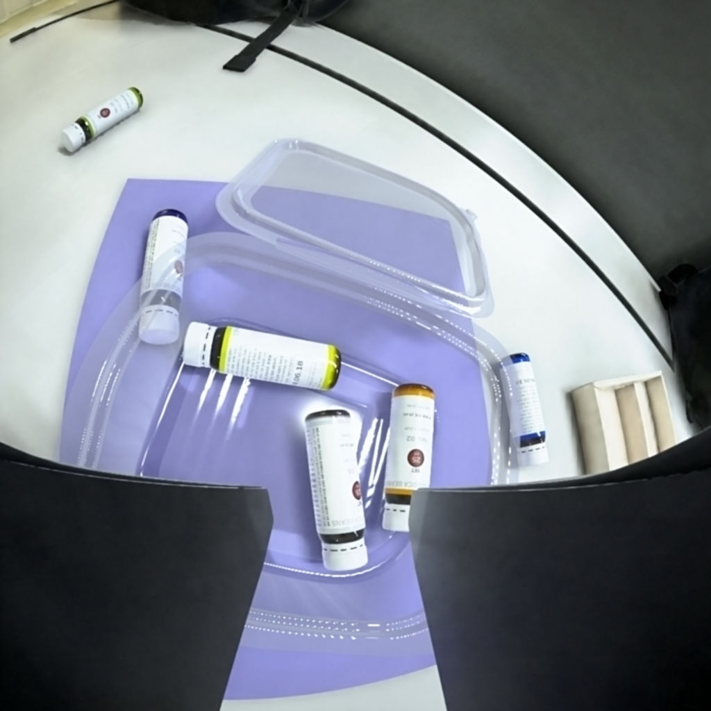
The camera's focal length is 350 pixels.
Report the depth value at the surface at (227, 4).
28.5 cm.
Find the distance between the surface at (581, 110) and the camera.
33.7 cm.
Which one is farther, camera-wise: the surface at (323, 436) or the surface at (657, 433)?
The surface at (657, 433).
